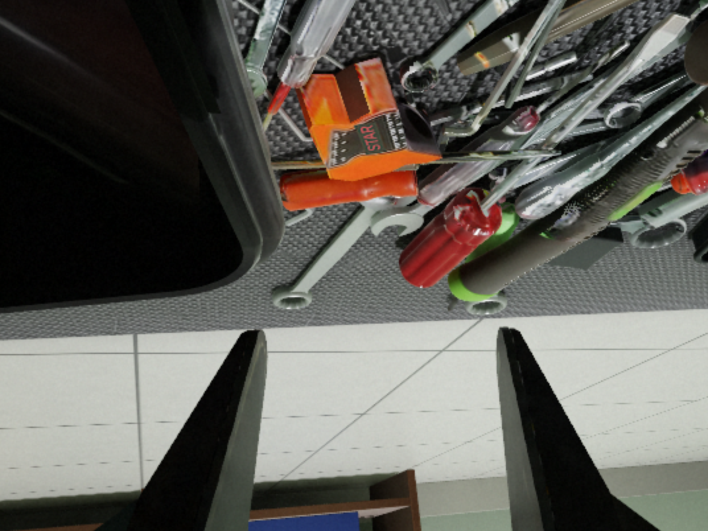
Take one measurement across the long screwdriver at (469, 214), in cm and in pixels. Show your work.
True size: about 2.9 cm
Edges: (453, 198), (491, 235)
Apparent size = sqrt((491 - 453)^2 + (235 - 198)^2) = 53 px
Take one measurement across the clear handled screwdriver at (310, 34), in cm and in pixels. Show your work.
True size: about 1.5 cm
Edges: (294, 26), (329, 45)
Apparent size = sqrt((329 - 294)^2 + (45 - 26)^2) = 40 px
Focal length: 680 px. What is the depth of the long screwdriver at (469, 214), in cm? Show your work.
Distance from the camera = focal length * true size / apparent size = 680 * 2.9 / 53 = 37.2 cm
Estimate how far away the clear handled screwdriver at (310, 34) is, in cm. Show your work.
Distance from the camera = focal length * true size / apparent size = 680 * 1.5 / 40 = 25.5 cm
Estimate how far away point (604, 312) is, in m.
0.636
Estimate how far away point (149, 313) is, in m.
0.516
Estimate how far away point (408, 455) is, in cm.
140.3
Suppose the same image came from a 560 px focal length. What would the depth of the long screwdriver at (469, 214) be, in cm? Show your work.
Distance from the camera = focal length * true size / apparent size = 560 * 2.9 / 53 = 30.6 cm
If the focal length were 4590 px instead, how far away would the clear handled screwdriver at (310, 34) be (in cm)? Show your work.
Distance from the camera = focal length * true size / apparent size = 4590 * 1.5 / 40 = 172.1 cm
